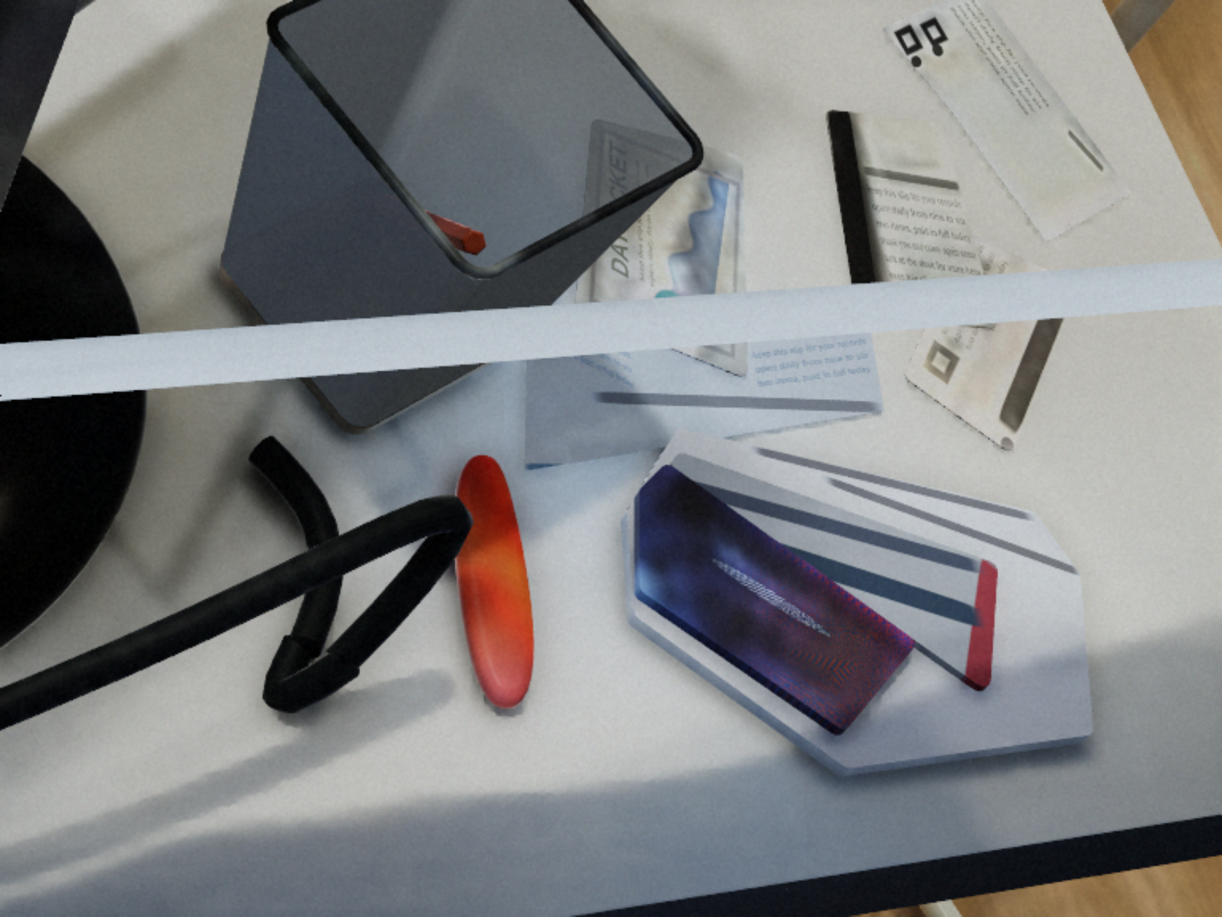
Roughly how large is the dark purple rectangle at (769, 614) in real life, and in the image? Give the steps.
Actual span ≈ 8.7 cm
Opposite edges: (633, 517), (878, 692)
Apparent span = √((878 - 633)² + (692 - 517)²) = 301 px
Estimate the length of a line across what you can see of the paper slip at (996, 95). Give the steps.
Actual span ≈ 9.3 cm
Opposite edges: (929, 7), (1089, 216)
Apparent span = √((1089 - 929)² + (216 - 7)²) = 263 px
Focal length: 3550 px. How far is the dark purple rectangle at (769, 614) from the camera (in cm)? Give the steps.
Depth = focal length × actual span / apparent span = 3550 × 8.7 / 301 = 102.6 cm
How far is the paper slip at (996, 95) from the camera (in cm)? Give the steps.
Depth = focal length × actual span / apparent span = 3550 × 9.3 / 263 = 125.5 cm
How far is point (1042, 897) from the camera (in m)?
1.990
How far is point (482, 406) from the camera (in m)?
1.046
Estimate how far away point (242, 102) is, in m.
1.075
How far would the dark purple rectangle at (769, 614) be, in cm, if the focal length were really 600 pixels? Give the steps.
Depth = focal length × actual span / apparent span = 600 × 8.7 / 301 = 17.3 cm
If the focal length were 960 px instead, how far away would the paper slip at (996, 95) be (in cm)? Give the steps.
Depth = focal length × actual span / apparent span = 960 × 9.3 / 263 = 33.9 cm
